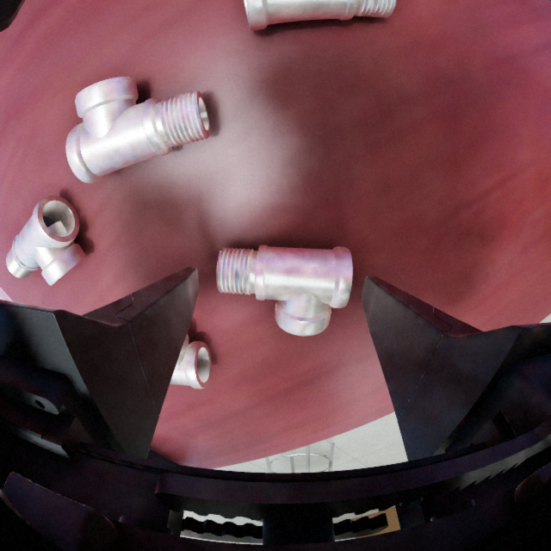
**What's the camera's distance to point (331,61), in centimeters?**
8.7 centimeters

**depth of the silver pipe fitting at (301,283)
Give it in centimeters.**
10.8 centimeters

**the depth at point (295,442), in centimeters?**
21.0 centimeters

